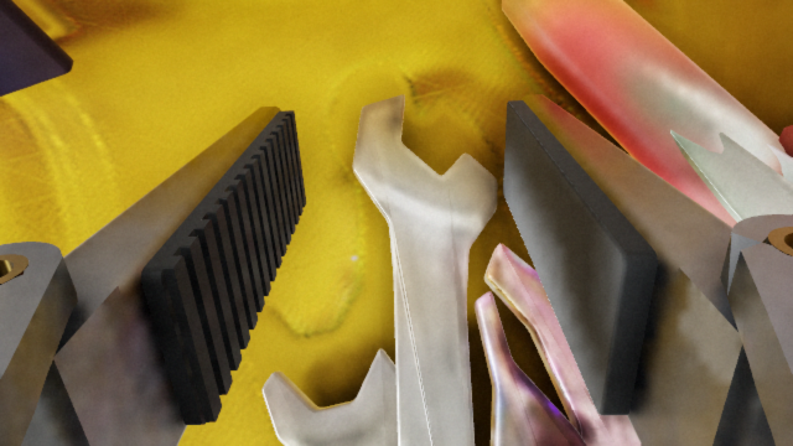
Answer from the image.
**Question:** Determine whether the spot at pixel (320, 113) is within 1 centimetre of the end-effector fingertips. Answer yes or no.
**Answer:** no

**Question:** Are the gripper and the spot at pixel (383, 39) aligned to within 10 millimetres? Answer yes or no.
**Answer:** no

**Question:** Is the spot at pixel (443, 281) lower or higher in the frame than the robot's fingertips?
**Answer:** lower

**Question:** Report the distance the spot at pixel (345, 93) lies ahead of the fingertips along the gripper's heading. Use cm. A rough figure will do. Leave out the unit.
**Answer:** 2

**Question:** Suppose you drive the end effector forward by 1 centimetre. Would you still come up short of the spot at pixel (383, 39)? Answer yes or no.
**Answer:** yes

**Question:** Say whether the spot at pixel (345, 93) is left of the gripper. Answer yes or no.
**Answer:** yes

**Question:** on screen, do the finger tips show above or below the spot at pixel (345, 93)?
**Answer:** below

